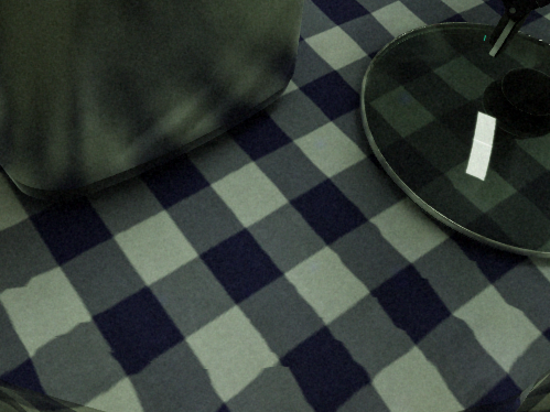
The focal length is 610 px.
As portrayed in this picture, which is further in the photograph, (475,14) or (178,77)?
(475,14)

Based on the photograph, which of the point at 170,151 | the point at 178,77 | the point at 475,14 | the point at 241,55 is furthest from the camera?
the point at 475,14

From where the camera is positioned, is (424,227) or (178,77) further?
(424,227)

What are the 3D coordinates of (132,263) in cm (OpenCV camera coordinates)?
(-9.3, 3.8, 39.7)

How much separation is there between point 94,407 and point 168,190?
0.157 meters

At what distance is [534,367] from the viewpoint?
1.320ft

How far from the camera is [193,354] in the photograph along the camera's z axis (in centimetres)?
37.0

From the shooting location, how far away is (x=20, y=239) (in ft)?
1.290

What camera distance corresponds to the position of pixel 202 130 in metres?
0.429

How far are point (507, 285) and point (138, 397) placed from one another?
262mm

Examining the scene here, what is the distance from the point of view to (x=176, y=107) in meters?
0.390

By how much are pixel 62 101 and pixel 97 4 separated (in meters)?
0.064

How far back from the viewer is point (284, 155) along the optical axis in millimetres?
468

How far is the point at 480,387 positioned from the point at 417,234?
0.371ft

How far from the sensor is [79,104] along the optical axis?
338mm

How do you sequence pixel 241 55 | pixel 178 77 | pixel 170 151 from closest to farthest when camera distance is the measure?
1. pixel 178 77
2. pixel 241 55
3. pixel 170 151

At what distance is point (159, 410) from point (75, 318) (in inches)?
3.02

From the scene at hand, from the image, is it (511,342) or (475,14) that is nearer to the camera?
(511,342)

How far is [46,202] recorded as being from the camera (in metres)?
0.412

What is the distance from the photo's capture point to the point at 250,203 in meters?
0.439

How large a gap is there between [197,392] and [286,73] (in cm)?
24.1

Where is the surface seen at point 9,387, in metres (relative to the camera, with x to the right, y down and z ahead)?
(-0.154, 0.105, 0.347)

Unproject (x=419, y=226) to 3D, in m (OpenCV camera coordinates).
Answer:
(0.105, 0.015, 0.451)
